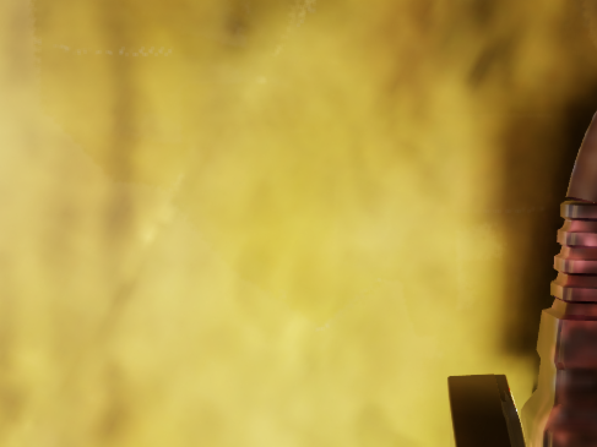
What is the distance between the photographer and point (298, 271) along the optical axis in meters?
0.196

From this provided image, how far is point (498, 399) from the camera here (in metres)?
0.154

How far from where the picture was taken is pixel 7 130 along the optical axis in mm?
191

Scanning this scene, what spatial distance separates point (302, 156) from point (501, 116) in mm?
27

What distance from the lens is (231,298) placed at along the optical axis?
197 mm

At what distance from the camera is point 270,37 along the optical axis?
187mm

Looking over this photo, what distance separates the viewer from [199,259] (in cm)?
19.6

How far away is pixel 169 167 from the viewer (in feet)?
0.630

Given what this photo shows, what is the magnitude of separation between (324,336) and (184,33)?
4.7 cm

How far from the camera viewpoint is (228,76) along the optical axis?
188 mm

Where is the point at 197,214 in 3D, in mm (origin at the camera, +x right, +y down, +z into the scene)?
(-14, -1, 194)

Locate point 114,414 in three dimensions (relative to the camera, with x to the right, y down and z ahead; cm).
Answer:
(-2.6, 2.7, 20.3)

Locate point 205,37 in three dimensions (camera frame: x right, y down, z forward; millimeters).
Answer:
(-12, -25, 187)

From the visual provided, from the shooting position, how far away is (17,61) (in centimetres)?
18.8
